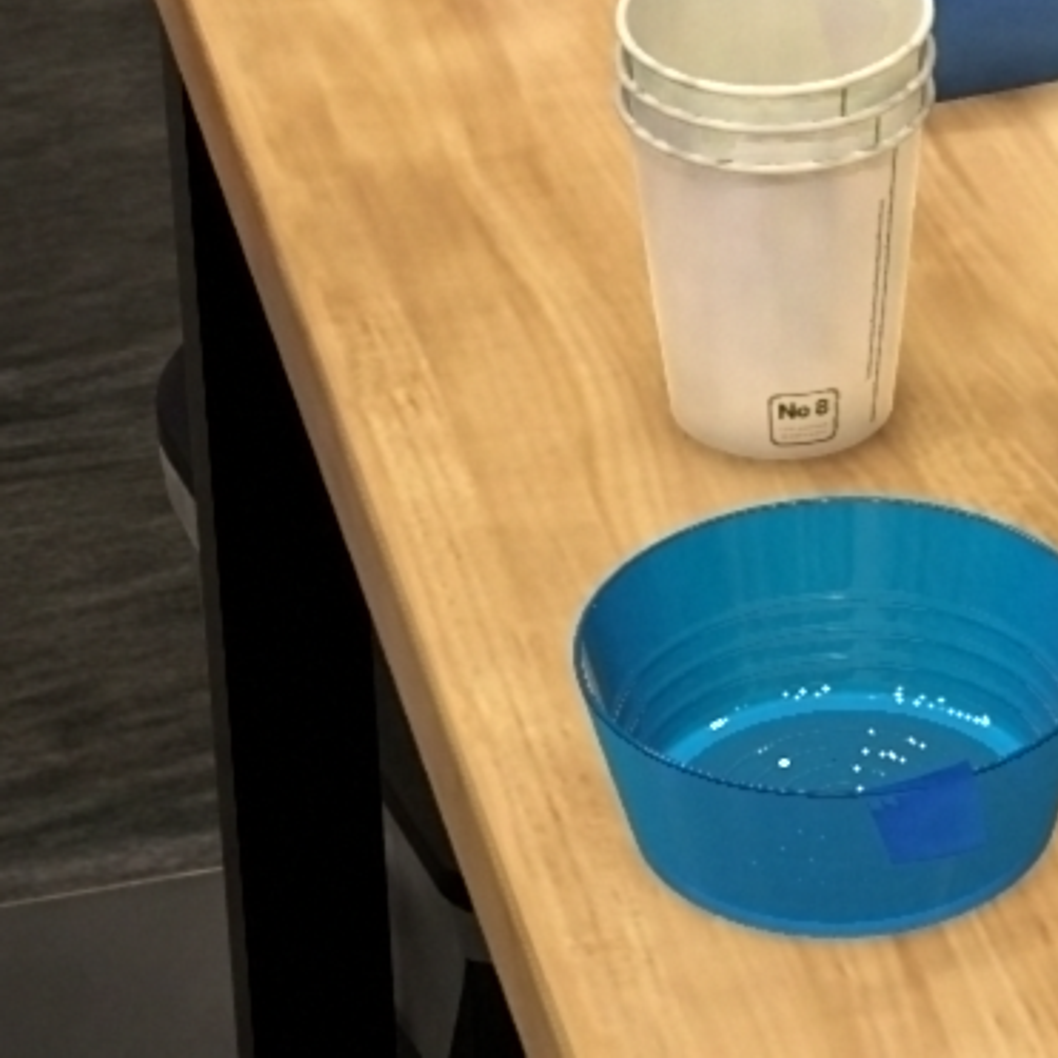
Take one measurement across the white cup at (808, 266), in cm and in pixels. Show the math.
Real size ≈ 6.4 cm
Endpoints: (647, 268), (909, 266)
Size in pixels = √((909 - 647)² + (268 - 266)²) = 262 px
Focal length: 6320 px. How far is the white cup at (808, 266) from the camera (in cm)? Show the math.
Distance = focal length · real size / size in pixels = 6320 · 6.4 / 262 = 154.4 cm
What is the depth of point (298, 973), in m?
2.09
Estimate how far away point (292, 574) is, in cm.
202.2
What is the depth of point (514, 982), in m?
1.41
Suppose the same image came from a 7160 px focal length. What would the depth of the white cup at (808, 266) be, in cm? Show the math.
Distance = focal length · real size / size in pixels = 7160 · 6.4 / 262 = 174.9 cm
